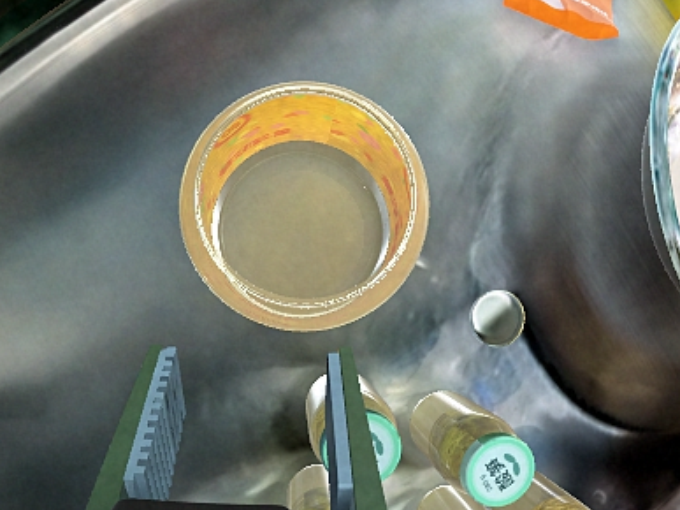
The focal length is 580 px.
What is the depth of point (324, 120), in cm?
41.0
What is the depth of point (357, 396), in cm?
13.3
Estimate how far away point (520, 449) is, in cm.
34.8
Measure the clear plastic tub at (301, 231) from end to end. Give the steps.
Actual span ≈ 13.1 cm
Edge pixels: (303, 80), (303, 330)
Apparent span = 330 - 80 = 250 px
